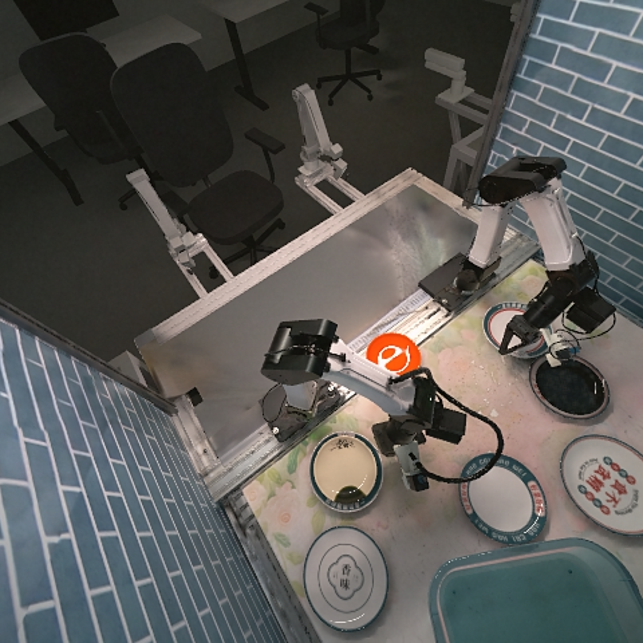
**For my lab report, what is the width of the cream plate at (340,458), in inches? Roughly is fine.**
6 in

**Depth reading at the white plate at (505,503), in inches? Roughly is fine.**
29 in

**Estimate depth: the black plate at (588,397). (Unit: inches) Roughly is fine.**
33 in

